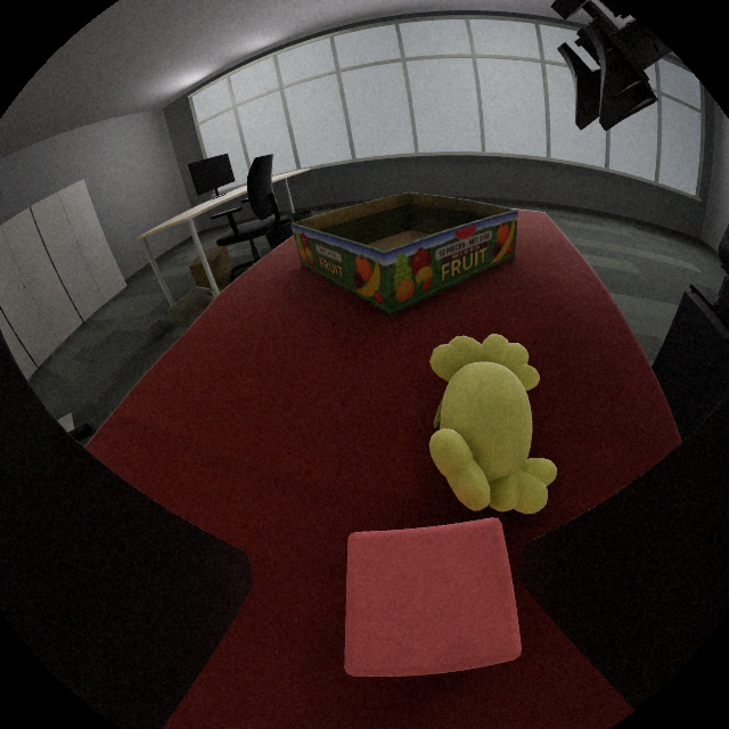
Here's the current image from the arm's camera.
What depth would a depth sensor at the camera report for the pale yellow toy animal at (475, 453), in millimeters?
About 144 millimeters
From where this photo was taken, how far away is the fruit box at (420, 239), in millimeters?
About 297 millimeters
What's the distance from my viewpoint to the pink block at (457, 624), in millimeters?
About 73 millimeters
Tell me if the surface at (419, 309) is farther away than the surface at (661, 437). Return a boolean.
True
what is distance of the surface at (464, 463) to the camera
Report lengths in millimeters.
About 137 millimeters
